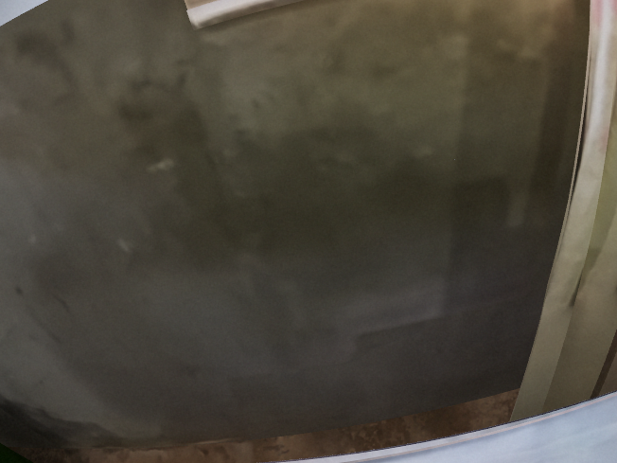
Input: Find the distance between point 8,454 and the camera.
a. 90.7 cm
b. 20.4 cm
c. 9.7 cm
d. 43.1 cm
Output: a.
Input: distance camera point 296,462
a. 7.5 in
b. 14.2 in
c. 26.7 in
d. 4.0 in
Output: b.
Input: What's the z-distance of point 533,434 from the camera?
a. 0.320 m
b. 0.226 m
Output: b.
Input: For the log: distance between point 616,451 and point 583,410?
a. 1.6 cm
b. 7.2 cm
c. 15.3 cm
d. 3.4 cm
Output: d.
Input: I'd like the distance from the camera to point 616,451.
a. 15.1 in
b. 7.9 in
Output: b.
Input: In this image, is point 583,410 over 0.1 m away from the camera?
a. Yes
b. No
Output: a.
